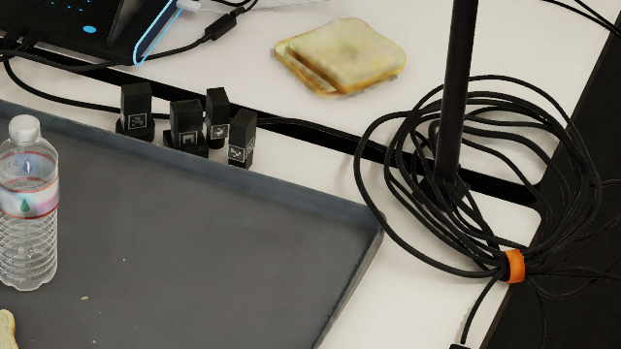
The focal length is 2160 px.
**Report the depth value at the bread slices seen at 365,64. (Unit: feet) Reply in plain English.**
In this image, the depth of the bread slices seen at 365,64 is roughly 8.0 feet.

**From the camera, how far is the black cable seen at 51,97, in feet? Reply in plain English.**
As far as I can tell, the black cable seen at 51,97 is 7.8 feet from the camera.

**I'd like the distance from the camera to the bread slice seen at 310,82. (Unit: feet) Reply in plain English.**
Along the camera's viewing axis, the bread slice seen at 310,82 is 7.9 feet out.

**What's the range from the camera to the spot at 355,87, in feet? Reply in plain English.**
The distance from the camera to the spot at 355,87 is 7.9 feet.

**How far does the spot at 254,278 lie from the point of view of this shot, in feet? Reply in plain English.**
The distance from the camera to the spot at 254,278 is 7.2 feet.

